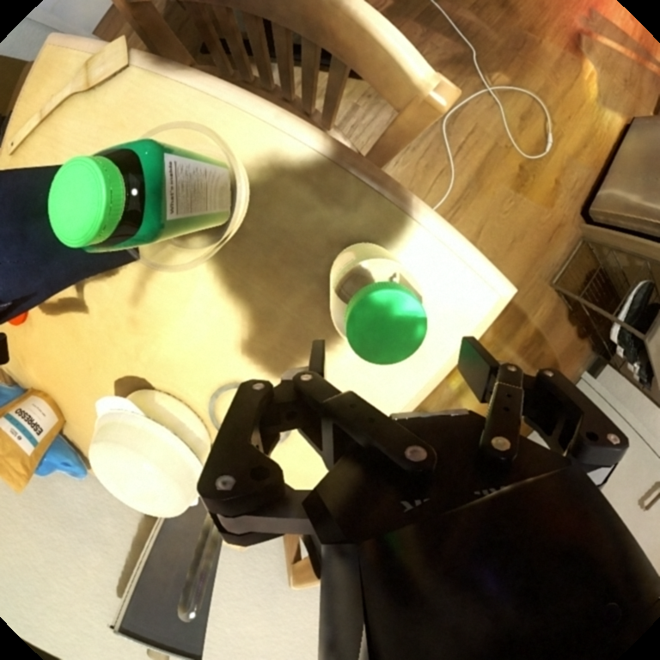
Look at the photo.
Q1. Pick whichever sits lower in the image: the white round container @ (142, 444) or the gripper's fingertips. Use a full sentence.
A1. The white round container @ (142, 444) is lower in the image.

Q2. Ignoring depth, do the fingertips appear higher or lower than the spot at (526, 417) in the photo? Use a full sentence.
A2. In the photo, the fingertips appear higher than the spot at (526, 417).

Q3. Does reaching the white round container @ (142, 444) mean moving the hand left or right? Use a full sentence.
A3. Relative to the gripper, the white round container @ (142, 444) is on the left.

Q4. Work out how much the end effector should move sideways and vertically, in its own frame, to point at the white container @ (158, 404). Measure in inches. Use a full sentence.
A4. To center the white container @ (158, 404) on the tool axis, the gripper moves 11.6 inches left and 7.0 inches down.

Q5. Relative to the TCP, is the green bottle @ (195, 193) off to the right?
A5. No

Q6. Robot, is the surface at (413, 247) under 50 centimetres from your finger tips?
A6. Yes

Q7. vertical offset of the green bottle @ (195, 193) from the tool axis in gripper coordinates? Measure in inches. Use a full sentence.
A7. The up/down move of the end effector in its own frame that lines it up with the green bottle @ (195, 193) is 3.8 inches up.

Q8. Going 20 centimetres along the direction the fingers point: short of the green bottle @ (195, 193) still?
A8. No

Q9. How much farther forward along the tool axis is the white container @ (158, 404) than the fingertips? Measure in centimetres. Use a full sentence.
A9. The along-axis distance from the fingertips to the white container @ (158, 404) works out to 16.2 centimetres.

